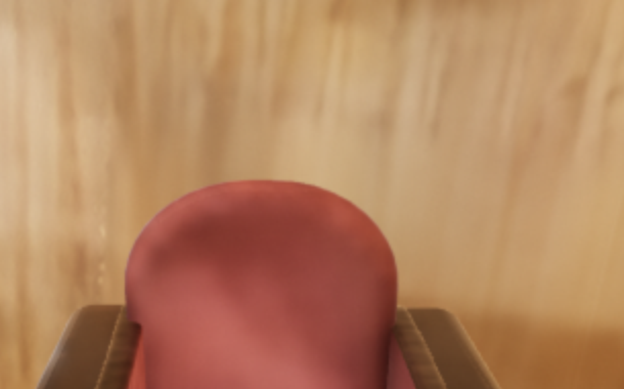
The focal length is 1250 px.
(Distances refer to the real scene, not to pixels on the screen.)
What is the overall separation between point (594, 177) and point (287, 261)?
94mm

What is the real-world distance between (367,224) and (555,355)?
107 millimetres

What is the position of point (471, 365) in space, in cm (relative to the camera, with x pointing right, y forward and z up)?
(1.1, 8.8, -1.2)

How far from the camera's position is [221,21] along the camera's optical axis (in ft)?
0.54

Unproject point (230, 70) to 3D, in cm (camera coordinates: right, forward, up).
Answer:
(-1.1, 16.7, 1.6)

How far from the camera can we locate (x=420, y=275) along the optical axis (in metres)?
0.18

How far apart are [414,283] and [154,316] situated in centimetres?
9.3

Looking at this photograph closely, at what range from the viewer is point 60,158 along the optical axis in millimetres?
172

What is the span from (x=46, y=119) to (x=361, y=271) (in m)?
0.09

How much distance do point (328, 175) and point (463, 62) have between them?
2.4cm

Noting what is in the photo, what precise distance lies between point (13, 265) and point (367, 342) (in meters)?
0.10

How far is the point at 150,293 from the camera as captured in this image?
0.09 m

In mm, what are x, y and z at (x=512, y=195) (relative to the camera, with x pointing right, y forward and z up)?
(28, 178, 0)

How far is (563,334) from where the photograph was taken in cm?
19.0

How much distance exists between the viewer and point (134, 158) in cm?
17.2

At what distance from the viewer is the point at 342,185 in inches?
6.93

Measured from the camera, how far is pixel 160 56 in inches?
6.51

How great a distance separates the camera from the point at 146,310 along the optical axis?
9.5 cm
